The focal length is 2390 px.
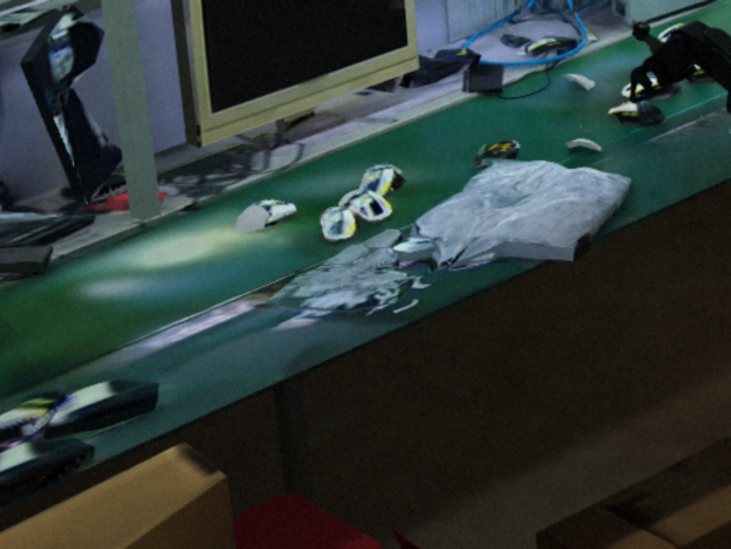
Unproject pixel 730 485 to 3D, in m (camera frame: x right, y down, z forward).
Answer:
(0.689, 0.398, 4.517)

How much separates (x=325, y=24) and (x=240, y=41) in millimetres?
212

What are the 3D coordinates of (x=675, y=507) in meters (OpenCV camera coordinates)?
(0.578, 0.434, 4.460)

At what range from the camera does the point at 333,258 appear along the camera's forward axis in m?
4.39

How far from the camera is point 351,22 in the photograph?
4.92 meters

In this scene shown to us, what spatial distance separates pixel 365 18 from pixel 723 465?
1.18 metres

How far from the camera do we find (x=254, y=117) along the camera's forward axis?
4.83 metres

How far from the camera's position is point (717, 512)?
4.43 m

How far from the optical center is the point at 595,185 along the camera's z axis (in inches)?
178.26

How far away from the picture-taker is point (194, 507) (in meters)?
3.70

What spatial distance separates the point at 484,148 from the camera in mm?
4746

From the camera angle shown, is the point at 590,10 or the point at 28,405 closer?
the point at 28,405

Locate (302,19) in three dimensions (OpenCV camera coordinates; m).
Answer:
(-0.127, -0.514, 4.834)

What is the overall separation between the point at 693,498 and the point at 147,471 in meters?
1.19

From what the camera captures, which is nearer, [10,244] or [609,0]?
[10,244]

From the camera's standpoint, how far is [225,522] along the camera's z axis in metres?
3.77

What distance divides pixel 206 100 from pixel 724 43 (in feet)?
3.35

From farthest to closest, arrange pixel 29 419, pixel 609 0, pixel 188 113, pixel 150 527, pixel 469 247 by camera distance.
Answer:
pixel 609 0 > pixel 188 113 > pixel 469 247 > pixel 29 419 > pixel 150 527

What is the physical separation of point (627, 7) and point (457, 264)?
1.23m

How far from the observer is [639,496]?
4.51 metres

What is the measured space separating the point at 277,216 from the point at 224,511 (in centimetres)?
95.1

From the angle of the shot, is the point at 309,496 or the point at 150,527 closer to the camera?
the point at 150,527

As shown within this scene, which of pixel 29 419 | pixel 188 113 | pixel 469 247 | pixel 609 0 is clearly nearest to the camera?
pixel 29 419
